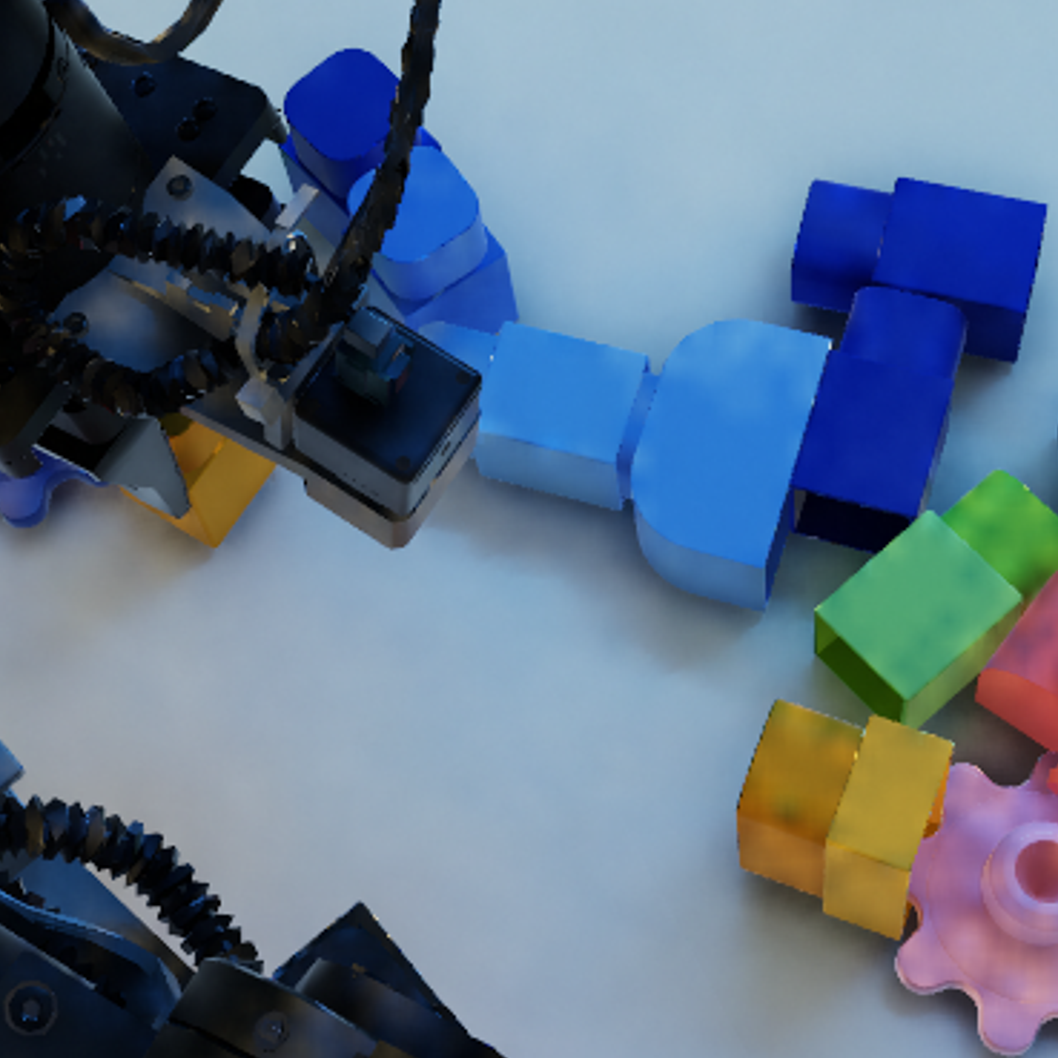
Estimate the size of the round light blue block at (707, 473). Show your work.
Real size: about 6.8 cm
Endpoints: (681, 587), (743, 318)
Size in pixels = sqrt((743 - 681)^2 + (587 - 318)^2) = 276 px
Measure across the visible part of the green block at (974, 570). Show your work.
Real size: about 6.4 cm
Endpoints: (848, 684), (1046, 506)
Size in pixels = sqrt((1046 - 848)^2 + (684 - 506)^2) = 266 px
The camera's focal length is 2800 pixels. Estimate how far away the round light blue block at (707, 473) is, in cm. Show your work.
Distance = focal length * real size / size in pixels = 2800 * 6.8 / 276 = 69.0 cm
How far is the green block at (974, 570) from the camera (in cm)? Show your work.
Distance = focal length * real size / size in pixels = 2800 * 6.4 / 266 = 67.4 cm
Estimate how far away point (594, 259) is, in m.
0.738
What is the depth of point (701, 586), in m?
0.686
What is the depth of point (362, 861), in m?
0.676
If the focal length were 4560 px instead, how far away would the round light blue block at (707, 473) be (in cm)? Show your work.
Distance = focal length * real size / size in pixels = 4560 * 6.8 / 276 = 112.3 cm
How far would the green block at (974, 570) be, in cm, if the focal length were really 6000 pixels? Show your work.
Distance = focal length * real size / size in pixels = 6000 * 6.4 / 266 = 144.4 cm
